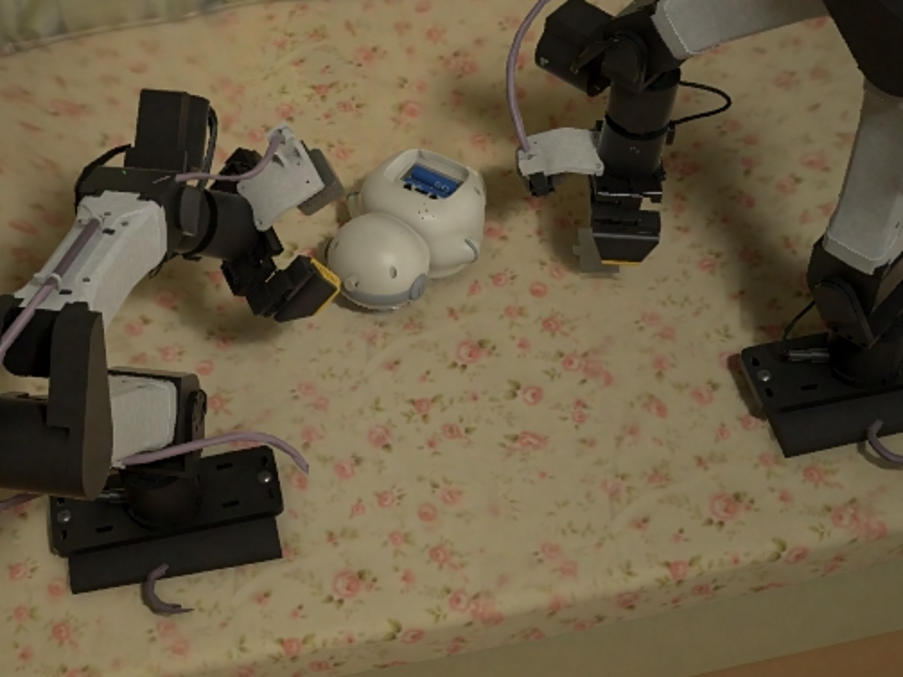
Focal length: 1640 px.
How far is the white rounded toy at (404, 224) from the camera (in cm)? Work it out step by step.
Physical span ≈ 11.9 cm
Opposite edges: (371, 174), (440, 278)
Apparent span = √((440 - 371)² + (278 - 174)²) = 125 px
Distance = focal length × physical span / apparent span = 1640 × 11.9 / 125 = 156.1 cm
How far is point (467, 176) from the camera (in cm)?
156.1
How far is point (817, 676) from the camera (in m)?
1.556
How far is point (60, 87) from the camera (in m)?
1.804
